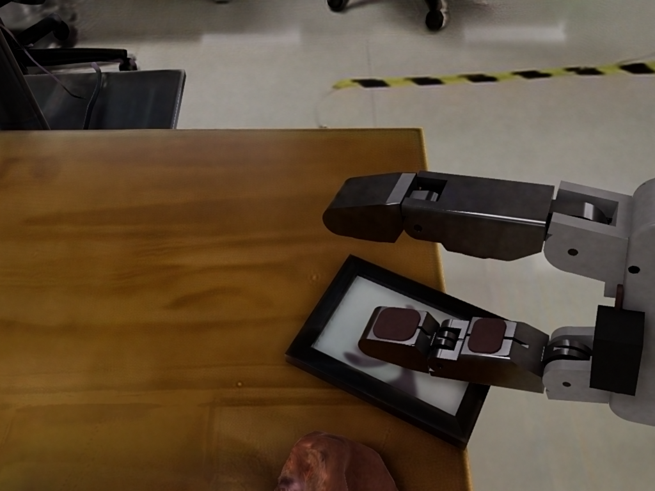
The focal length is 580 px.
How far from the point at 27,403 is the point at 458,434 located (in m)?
0.339

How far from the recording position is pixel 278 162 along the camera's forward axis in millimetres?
633

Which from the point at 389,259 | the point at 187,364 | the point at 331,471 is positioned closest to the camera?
the point at 331,471

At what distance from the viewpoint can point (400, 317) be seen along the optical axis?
16.47 inches

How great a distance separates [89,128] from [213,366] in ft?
1.782

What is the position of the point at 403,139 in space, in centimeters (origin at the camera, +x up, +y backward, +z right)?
(11.8, -65.2, 8.5)

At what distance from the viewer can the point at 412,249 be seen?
1.824 ft

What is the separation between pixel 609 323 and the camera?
29.7cm

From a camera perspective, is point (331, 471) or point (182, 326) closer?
point (331, 471)

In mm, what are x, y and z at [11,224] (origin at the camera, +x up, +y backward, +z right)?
(21, -585, -317)

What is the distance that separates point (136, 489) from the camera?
0.424m

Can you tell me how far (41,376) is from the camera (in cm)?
48.1

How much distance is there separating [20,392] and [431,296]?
0.348 meters

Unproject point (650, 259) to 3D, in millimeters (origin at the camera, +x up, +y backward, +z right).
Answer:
(-7, -276, 153)

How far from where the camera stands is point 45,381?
1.567 ft

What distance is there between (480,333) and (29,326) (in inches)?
15.08

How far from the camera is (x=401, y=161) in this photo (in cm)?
63.0

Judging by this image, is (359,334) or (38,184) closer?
(359,334)

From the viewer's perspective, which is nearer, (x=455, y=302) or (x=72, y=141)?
(x=455, y=302)

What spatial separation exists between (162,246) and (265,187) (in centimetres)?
12.2

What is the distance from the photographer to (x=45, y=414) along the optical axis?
1.510 feet

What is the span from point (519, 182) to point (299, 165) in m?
0.342

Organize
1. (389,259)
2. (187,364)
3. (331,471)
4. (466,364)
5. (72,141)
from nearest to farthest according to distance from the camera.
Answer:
(331,471) → (466,364) → (187,364) → (389,259) → (72,141)
